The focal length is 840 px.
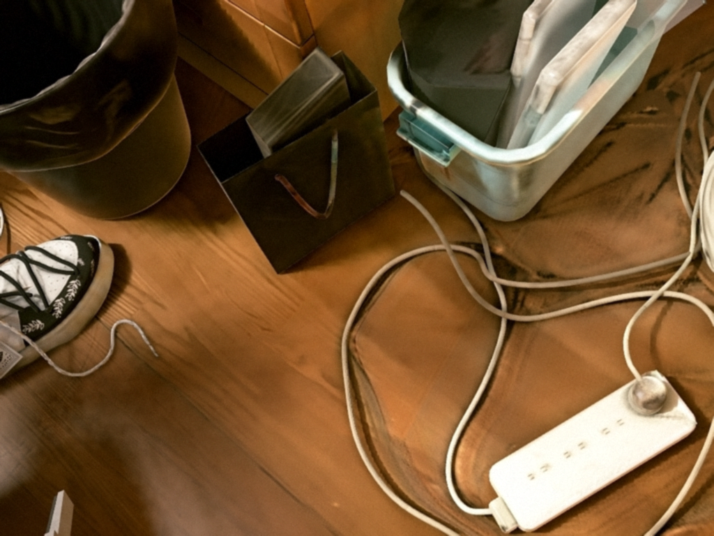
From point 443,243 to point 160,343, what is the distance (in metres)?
0.335

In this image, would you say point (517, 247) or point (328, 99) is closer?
point (328, 99)

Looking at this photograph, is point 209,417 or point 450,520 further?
point 209,417

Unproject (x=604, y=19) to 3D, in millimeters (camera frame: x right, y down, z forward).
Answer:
(220, -220, 740)

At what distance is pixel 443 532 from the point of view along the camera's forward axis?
0.811 metres

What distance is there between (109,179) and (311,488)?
1.278 feet

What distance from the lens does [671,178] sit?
92.4 centimetres

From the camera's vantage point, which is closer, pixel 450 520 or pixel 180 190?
pixel 450 520

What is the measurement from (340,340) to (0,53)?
19.76 inches

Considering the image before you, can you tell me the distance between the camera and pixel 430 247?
0.925 meters

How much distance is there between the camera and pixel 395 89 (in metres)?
0.808

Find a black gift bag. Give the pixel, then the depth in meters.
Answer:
(347, 150), 0.820 meters

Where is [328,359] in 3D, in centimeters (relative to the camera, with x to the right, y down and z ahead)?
(-3.0, 9.8, 89.7)

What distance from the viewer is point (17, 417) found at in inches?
36.28

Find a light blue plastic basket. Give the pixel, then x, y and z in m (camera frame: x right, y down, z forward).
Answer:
[455, 149], at (0.094, -0.113, 0.799)

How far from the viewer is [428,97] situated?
841mm

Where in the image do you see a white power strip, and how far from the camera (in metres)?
(604, 437), 0.797 metres

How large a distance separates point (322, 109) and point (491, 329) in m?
0.299

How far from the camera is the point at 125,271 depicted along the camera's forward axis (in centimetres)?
97.5

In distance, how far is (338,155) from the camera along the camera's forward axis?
818 mm
